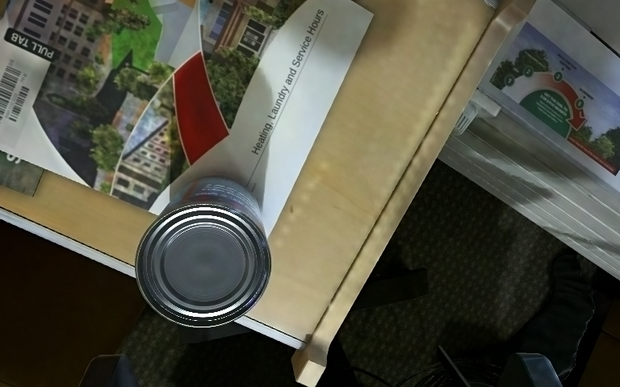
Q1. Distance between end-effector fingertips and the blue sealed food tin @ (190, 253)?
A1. I estimate 140 millimeters.

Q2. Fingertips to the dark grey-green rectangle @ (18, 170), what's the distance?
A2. Roughly 302 millimeters.

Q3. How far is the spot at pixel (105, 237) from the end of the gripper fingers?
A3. I'd put it at 276 millimeters.

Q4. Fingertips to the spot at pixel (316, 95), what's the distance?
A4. 255 millimeters.

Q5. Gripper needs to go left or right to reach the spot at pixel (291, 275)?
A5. Looks like left.

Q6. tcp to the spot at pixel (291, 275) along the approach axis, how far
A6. It's 189 millimeters.

